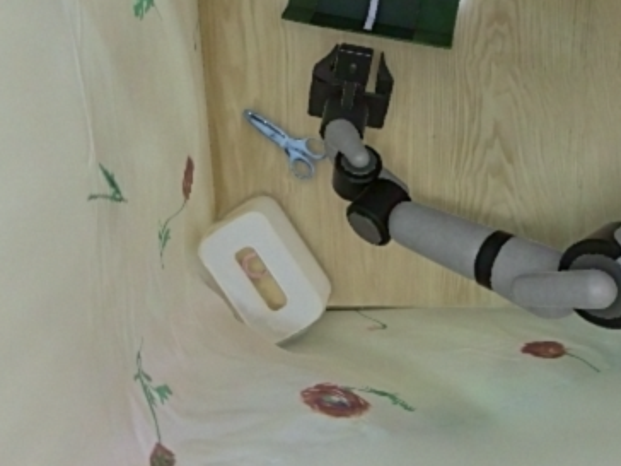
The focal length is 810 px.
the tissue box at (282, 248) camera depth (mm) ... 1117
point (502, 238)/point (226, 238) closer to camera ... point (502, 238)
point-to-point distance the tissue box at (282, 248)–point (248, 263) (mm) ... 110
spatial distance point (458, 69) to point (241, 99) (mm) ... 306
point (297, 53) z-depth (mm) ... 1118
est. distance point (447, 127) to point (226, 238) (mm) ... 344
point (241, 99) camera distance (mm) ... 1145
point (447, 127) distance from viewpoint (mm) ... 1128
